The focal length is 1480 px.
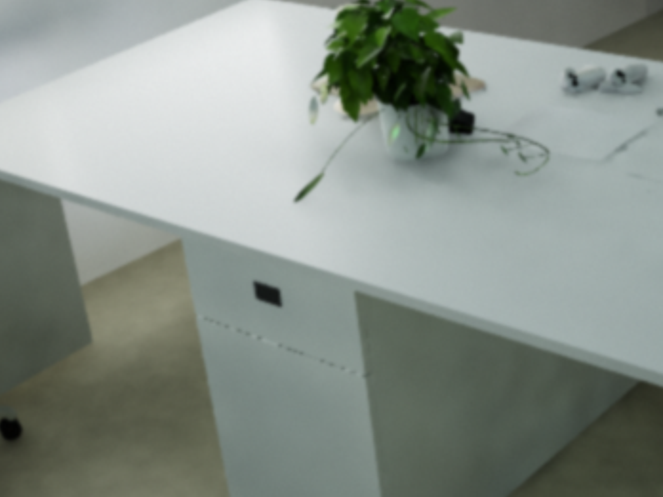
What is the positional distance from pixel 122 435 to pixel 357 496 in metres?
0.928

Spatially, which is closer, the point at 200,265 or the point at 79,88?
the point at 200,265

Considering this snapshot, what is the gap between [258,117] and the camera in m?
3.493

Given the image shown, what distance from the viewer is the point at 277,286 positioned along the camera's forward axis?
2885 millimetres

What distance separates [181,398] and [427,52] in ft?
4.171

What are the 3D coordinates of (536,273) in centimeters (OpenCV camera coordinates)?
(36.6, 4.4, 263.3)

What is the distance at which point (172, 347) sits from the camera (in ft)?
13.417

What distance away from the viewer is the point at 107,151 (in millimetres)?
3412

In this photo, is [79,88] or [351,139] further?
[79,88]

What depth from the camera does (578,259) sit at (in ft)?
8.723

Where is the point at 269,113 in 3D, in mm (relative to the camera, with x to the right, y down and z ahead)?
(-147, -320, 3507)

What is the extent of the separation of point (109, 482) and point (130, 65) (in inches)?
44.16

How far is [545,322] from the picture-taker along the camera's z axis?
247.3 centimetres

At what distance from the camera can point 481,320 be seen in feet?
8.259

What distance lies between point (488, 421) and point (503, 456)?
0.401 feet

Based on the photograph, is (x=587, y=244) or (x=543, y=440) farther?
(x=543, y=440)

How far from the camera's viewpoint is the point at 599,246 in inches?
106.10
